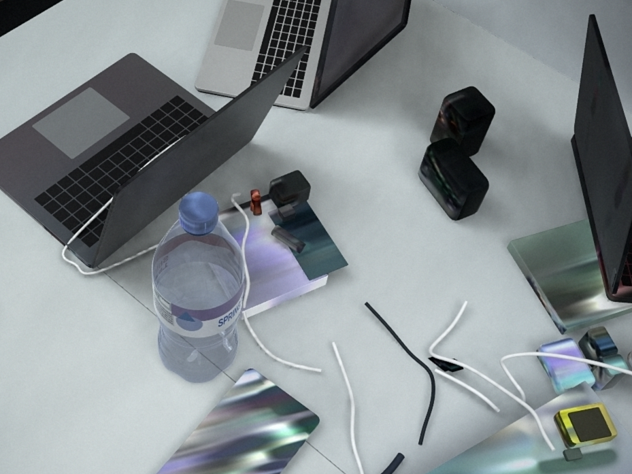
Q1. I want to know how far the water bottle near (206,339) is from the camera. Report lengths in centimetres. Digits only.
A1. 88.5

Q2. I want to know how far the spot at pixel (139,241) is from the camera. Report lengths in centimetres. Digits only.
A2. 108.9

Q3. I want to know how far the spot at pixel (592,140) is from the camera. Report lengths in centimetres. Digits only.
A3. 112.8

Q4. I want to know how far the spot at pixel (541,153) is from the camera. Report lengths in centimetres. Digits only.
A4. 127.7

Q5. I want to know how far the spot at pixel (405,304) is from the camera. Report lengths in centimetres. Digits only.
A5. 108.5

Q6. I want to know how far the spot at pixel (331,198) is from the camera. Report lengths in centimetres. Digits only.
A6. 117.3

